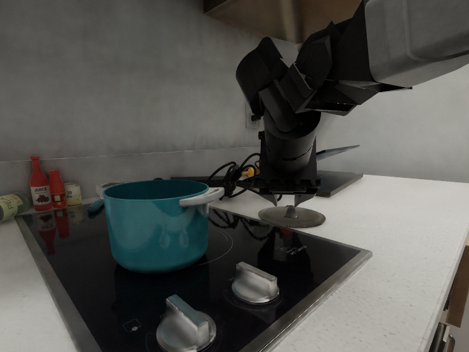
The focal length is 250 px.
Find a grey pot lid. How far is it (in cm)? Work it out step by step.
Pixel: (296, 213)
Edge pixels: (258, 216), (324, 216)
Apparent span = 324 - 258 = 66 px
True span: about 11.1 cm
Distance = focal length * true span / apparent span = 250 * 11.1 / 66 = 42.0 cm
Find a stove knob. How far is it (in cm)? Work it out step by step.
Pixel: (264, 292)
Edge pixels: (234, 278), (277, 297)
Apparent span = sqrt((277 - 234)^2 + (297 - 278)^2) = 47 px
True span: about 4.1 cm
Distance = focal length * true span / apparent span = 250 * 4.1 / 47 = 21.8 cm
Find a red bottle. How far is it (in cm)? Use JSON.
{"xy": [39, 202], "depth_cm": 50.7}
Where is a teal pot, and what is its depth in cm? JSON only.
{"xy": [168, 232], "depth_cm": 23.9}
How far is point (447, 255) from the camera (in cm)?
29.7
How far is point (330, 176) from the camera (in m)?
0.77
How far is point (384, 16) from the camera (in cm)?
16.7
